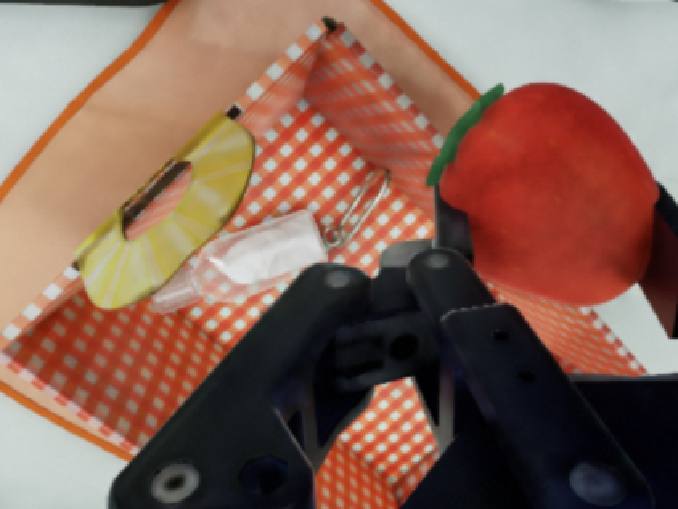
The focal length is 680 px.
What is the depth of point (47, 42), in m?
0.321
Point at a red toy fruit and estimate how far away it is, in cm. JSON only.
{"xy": [587, 193], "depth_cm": 14.4}
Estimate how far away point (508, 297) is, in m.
0.383
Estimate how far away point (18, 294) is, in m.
0.343
